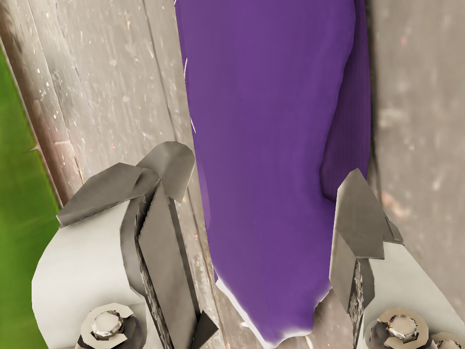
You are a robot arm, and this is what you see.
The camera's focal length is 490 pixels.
Centering the tool tip on the spot at (458, 136) calls for a sideways translation of 59mm right.
The side of the gripper that the spot at (2, 79) is on is the left.
Along where the gripper points, the separation between its tips and the spot at (2, 79) is 180mm.
